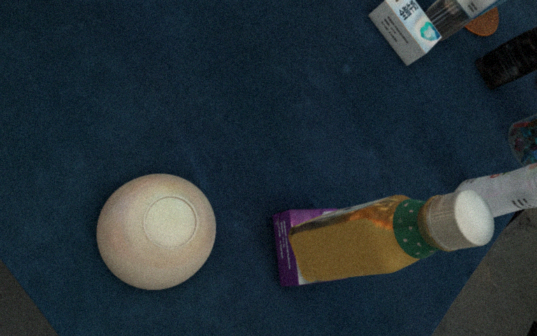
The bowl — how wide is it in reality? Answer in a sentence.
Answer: The bowl measures 10.9 cm across.
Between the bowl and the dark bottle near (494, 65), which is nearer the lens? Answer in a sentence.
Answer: In this photo, of the dark bottle near (494, 65) and the bowl, the one closer to the camera is the bowl.
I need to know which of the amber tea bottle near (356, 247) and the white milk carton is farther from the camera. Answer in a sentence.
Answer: Ranking the amber tea bottle near (356, 247) and the white milk carton by depth, the farther comes out as the white milk carton.
